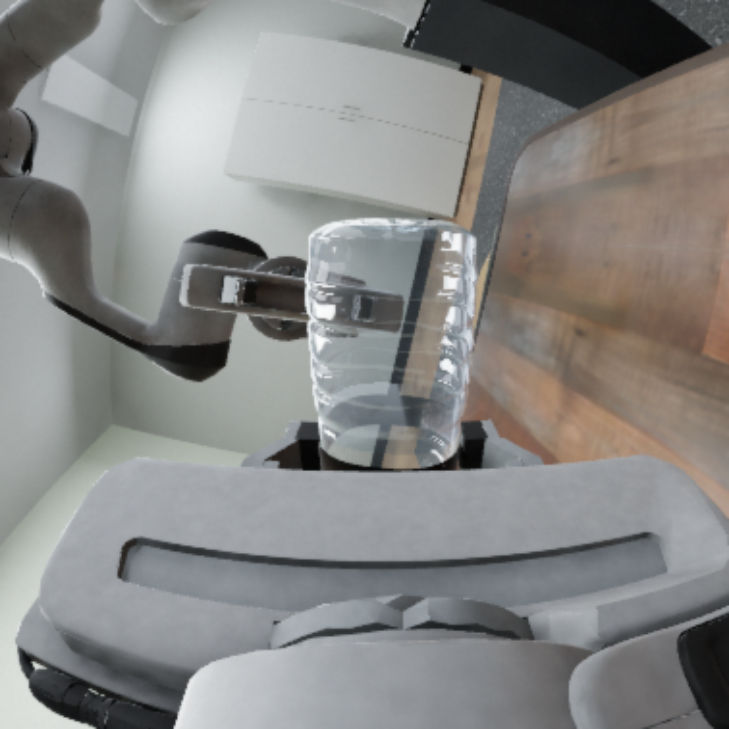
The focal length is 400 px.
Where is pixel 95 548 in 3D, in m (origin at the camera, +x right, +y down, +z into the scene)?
(-0.072, 0.050, 0.084)

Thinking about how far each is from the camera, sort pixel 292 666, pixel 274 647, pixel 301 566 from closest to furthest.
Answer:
pixel 292 666 < pixel 274 647 < pixel 301 566

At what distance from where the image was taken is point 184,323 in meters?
0.419

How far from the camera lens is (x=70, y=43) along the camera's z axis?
28.2cm

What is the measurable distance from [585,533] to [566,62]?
1.545ft

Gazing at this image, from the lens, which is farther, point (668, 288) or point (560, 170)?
point (560, 170)

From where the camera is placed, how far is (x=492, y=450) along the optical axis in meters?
0.149

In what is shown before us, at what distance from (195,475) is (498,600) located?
0.094 m

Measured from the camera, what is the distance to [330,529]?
98 millimetres

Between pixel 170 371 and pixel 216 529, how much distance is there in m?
0.386

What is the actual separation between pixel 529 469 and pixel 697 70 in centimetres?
25.3

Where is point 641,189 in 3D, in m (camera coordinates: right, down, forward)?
(0.177, -0.111, 0.199)

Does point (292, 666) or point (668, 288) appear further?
point (668, 288)

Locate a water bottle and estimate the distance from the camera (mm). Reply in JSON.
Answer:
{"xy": [382, 338], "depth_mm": 120}

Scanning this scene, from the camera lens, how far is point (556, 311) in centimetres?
29.4

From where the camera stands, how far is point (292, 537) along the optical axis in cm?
9.5

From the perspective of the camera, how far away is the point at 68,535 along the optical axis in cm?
8.6

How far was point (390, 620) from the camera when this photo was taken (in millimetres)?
60
